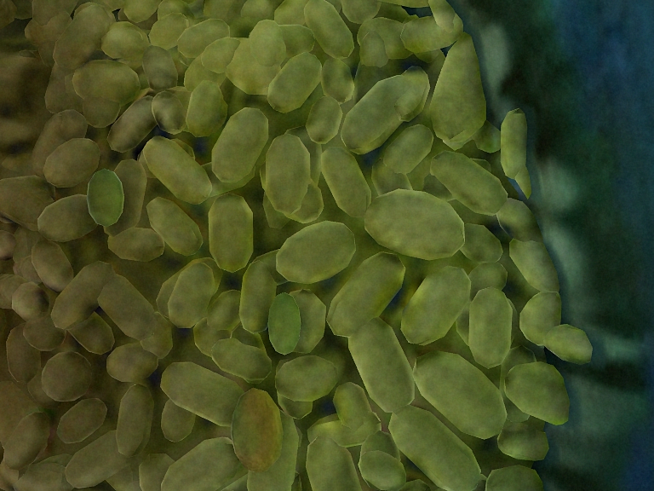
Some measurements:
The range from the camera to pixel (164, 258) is 15.2 cm.
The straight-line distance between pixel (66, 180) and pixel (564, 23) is 10.5 cm.
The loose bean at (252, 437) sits 13.3 cm from the camera.
